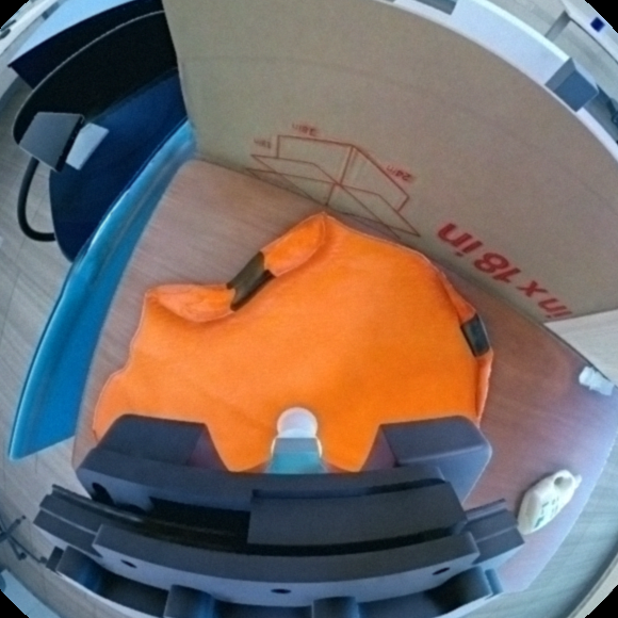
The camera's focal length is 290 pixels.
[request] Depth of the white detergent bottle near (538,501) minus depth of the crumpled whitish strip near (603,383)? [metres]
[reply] -0.036 meters
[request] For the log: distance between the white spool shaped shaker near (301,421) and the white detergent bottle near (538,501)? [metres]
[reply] 0.267 meters
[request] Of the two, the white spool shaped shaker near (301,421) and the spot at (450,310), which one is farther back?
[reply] The spot at (450,310)
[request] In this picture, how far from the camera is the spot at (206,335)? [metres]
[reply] 0.204 meters
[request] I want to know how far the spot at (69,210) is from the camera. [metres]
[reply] 0.419 meters
